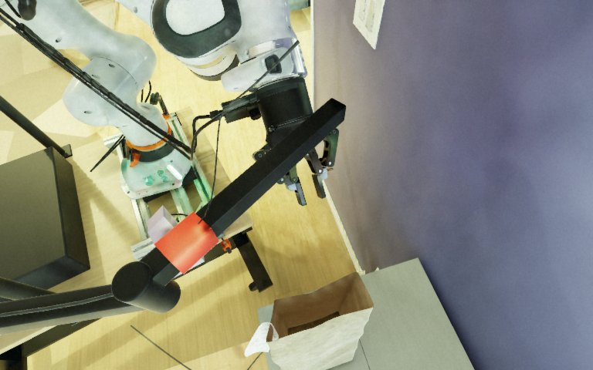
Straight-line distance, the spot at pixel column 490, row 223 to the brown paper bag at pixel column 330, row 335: 33.8 cm.
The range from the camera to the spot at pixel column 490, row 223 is 51.0 cm.
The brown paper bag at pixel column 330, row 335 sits 42.9 cm from the camera.
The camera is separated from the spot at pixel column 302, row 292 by 152.5 cm.
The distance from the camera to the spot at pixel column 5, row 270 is 71.2 cm.
